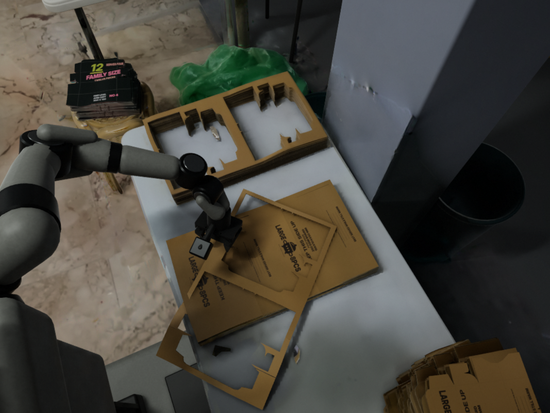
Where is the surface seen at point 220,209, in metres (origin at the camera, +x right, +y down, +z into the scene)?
(-0.124, 0.008, 0.943)

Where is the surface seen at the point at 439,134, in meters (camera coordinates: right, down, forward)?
(0.390, -0.169, 0.989)

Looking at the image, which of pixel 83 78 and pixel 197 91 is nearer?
pixel 83 78

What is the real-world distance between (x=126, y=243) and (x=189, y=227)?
91.2 centimetres

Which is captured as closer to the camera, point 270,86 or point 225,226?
point 225,226

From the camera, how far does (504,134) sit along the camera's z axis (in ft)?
7.400

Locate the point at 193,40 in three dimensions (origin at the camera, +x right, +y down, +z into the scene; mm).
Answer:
(-513, -1036, 2569)

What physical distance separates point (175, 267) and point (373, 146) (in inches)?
23.85

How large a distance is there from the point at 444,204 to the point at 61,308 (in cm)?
164.8

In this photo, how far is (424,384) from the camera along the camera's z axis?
885 mm

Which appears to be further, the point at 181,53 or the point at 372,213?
the point at 181,53

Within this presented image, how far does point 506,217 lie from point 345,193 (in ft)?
2.165

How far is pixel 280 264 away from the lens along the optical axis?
42.89 inches

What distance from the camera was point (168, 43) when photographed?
2.555 m

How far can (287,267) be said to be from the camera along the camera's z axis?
1087 millimetres

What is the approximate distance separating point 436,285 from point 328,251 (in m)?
0.988

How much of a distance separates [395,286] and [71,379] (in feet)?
2.573

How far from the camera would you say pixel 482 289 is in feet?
6.115

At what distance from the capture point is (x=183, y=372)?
1507 millimetres

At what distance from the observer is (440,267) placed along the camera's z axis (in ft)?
6.262

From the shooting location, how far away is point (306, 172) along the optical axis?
1.258 metres

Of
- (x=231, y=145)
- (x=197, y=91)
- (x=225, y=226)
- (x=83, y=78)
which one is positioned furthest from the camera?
(x=197, y=91)

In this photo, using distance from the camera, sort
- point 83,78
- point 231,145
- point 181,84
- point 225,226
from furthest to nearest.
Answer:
point 181,84 → point 83,78 → point 231,145 → point 225,226
